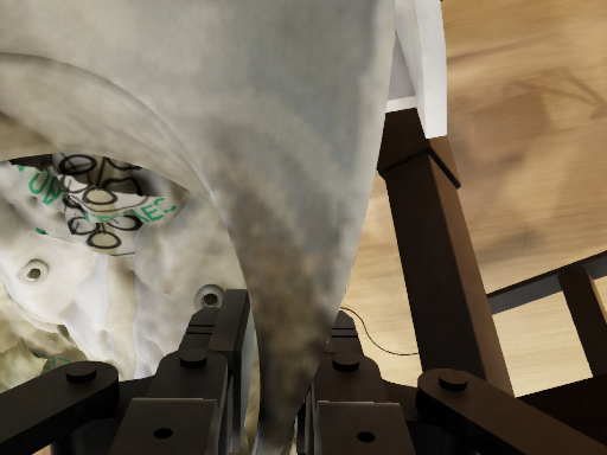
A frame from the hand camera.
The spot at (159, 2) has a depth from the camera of 0.130 metres.
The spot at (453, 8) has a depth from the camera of 0.958 metres.
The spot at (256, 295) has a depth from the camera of 0.125 metres.
